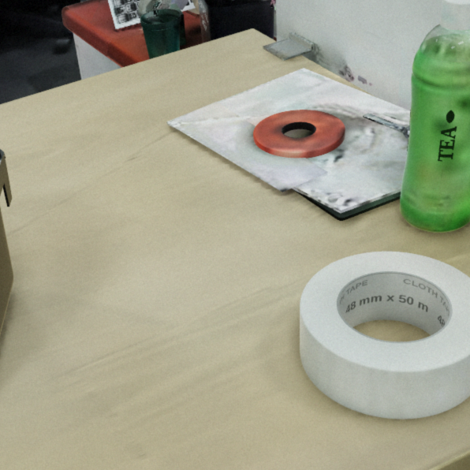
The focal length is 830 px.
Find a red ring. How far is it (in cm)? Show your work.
Location: (274, 131)
Edge pixels: (253, 134), (345, 134)
Span in pixels = 345 − 253 = 92 px
True span ≈ 9.8 cm
Depth = focal length × true span / span in pixels = 830 × 9.8 / 92 = 88.4 cm
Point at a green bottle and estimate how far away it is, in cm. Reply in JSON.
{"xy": [452, 52], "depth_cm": 65.2}
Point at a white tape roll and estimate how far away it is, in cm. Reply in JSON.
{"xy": [432, 286], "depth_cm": 62.2}
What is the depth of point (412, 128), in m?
0.712
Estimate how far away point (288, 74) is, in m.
1.035
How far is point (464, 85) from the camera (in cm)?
65.8
